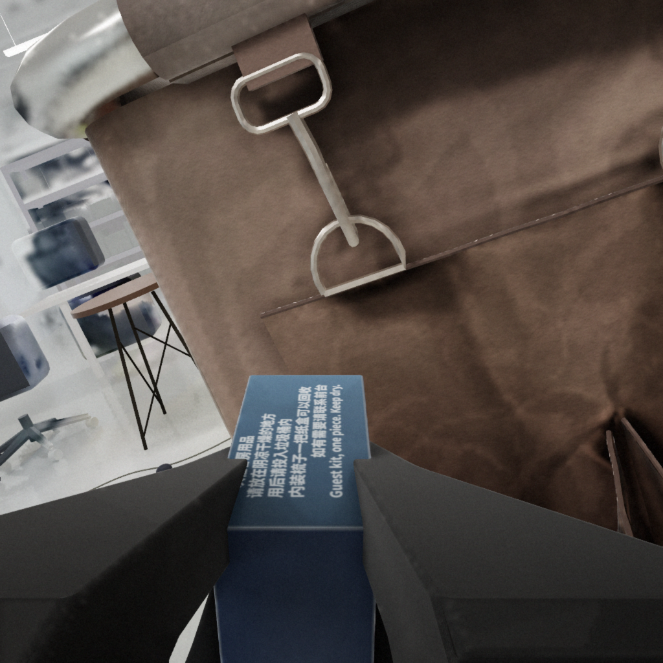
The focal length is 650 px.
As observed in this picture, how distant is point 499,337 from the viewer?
214mm

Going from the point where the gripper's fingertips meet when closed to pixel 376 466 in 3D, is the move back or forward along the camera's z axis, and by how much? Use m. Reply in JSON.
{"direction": "back", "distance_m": 0.036}

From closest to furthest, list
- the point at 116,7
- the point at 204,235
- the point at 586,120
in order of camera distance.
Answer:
the point at 116,7
the point at 586,120
the point at 204,235

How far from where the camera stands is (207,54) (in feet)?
0.58

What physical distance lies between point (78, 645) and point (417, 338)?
186 mm

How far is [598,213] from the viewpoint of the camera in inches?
7.47

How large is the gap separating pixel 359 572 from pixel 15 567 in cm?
4.0

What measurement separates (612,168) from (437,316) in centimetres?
6.9

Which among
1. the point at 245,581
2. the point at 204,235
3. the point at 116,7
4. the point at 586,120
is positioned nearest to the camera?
the point at 245,581

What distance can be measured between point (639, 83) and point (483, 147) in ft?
0.15

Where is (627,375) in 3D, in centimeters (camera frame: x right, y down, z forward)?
(9.9, 1.5, 21.8)

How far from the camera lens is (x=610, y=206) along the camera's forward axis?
189 millimetres

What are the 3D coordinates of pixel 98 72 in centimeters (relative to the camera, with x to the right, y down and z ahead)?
(-6.5, -7.2, 18.0)

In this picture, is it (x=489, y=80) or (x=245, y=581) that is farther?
(x=489, y=80)

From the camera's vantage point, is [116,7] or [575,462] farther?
[575,462]

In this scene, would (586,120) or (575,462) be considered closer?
(586,120)

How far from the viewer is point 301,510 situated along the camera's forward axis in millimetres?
69

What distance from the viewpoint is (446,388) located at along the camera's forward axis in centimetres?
22.6

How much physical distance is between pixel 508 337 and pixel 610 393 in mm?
42

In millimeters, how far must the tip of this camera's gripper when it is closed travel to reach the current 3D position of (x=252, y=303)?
127

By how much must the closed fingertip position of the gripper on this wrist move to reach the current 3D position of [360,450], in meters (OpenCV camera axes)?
(0.007, -0.009, -0.028)

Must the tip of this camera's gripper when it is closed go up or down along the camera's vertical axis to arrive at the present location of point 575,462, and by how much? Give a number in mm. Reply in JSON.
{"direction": "down", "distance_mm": 23}

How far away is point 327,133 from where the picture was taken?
0.20 metres

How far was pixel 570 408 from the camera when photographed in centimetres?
22.5

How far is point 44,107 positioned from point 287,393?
0.15m

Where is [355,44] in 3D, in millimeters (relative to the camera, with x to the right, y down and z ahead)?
(7, -85, 191)

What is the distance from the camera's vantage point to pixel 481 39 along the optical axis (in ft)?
0.61
